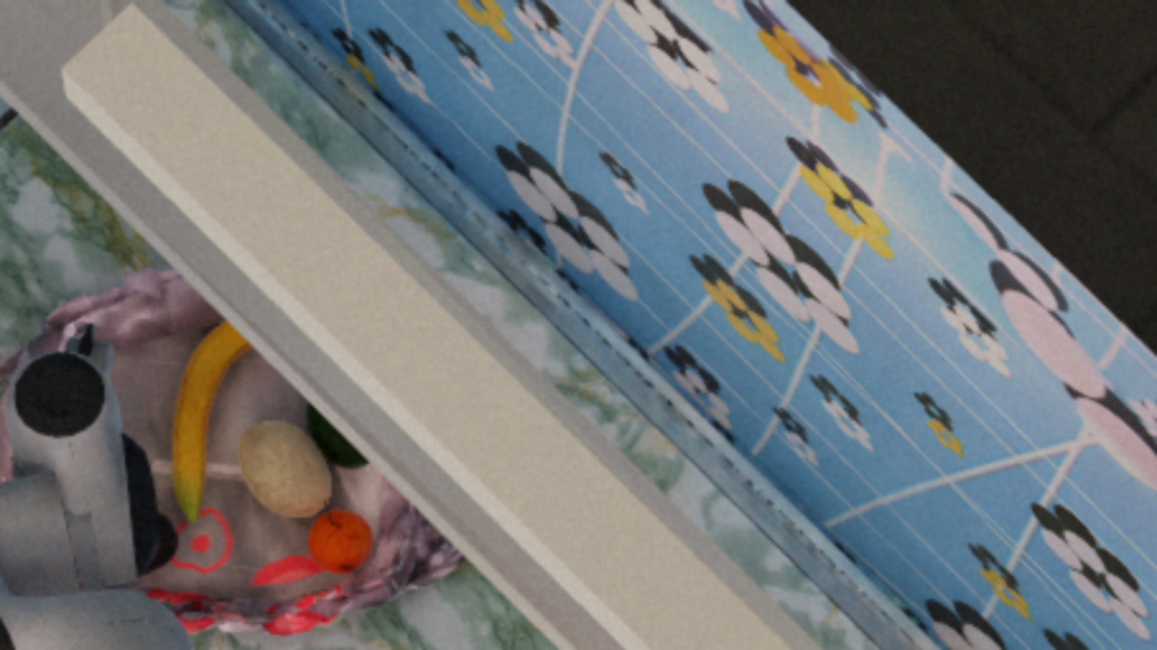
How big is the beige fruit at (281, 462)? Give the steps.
Physical size ≈ 8.5 cm
Endpoints: (262, 423), (308, 517)
Size in pixels = √((308 - 262)² + (517 - 423)²) = 105 px
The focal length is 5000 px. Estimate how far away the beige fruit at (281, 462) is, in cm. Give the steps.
Depth = focal length × physical size / size in pixels = 5000 × 8.5 / 105 = 404.8 cm
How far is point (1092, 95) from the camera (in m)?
4.949
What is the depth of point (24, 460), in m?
3.839
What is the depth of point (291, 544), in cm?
409.8
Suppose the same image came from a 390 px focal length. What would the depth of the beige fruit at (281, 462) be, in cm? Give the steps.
Depth = focal length × physical size / size in pixels = 390 × 8.5 / 105 = 31.6 cm
